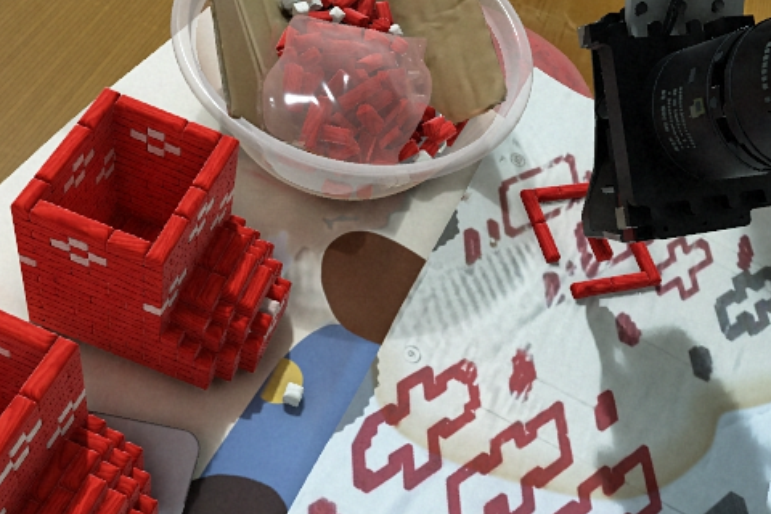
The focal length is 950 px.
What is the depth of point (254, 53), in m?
0.478
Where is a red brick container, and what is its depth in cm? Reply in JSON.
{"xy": [116, 272], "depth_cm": 37.6}
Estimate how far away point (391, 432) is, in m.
0.439
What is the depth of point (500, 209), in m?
0.535
